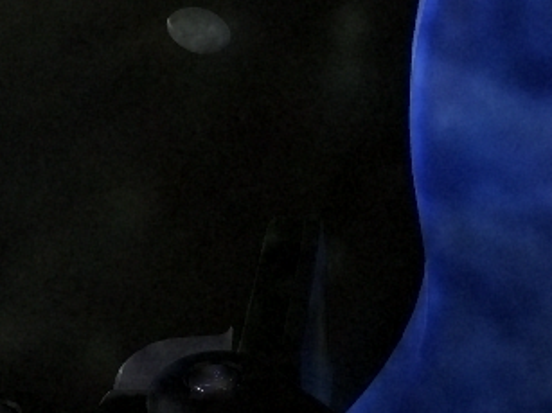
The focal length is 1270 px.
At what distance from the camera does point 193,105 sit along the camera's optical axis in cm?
17.7

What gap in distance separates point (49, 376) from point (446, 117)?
0.259 feet

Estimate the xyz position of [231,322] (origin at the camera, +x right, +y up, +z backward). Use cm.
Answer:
(-0.7, -1.7, -19.0)

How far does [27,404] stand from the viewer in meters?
0.112

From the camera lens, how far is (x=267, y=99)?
17.6 cm

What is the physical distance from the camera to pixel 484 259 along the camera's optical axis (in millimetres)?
160

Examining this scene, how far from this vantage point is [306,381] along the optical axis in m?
0.127

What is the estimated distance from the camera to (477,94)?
0.152 meters

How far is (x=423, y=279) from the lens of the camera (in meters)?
0.181

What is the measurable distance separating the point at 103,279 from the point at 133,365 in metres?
0.062

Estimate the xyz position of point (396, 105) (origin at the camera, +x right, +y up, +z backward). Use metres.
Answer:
(0.017, 0.014, -0.174)

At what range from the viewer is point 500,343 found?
165mm

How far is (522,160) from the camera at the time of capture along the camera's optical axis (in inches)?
6.09

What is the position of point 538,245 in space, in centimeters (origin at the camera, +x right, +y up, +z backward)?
(3.3, -0.5, -15.9)
